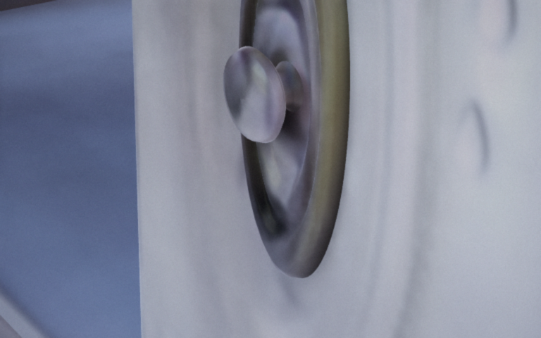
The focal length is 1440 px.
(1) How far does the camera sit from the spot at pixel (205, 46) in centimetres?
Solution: Roughly 43.3 centimeters from the viewpoint.
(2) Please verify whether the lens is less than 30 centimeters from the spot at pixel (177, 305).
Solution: No.
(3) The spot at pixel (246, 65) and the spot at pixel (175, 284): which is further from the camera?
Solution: That would be the spot at pixel (175, 284).
